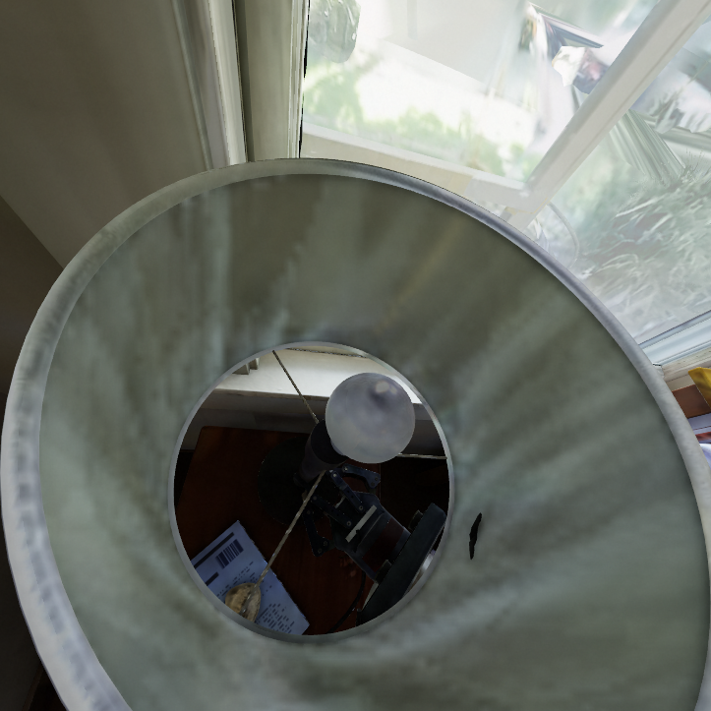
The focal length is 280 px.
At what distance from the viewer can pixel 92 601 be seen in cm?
6.5

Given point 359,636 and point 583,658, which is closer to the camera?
point 583,658

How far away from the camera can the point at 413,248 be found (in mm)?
227

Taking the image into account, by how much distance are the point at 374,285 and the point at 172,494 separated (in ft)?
0.82

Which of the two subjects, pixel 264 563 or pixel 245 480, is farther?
pixel 245 480

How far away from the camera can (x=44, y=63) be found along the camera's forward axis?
14.0 cm

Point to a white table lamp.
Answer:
[246,260]

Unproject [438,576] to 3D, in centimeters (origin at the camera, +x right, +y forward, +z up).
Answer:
(7.2, 24.1, -19.4)

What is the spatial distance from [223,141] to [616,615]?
314mm

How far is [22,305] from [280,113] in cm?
35.8

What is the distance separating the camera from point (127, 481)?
0.13m

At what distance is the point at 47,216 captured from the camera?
0.21 metres

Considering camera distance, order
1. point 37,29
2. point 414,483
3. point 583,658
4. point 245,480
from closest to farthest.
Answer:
point 583,658
point 37,29
point 245,480
point 414,483

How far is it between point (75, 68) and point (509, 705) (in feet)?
1.12

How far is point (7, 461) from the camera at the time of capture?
5.6 cm

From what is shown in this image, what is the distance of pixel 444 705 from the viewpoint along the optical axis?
11.5cm

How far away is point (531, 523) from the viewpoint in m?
0.19

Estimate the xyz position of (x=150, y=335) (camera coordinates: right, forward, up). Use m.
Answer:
(-0.103, 0.142, 0.010)
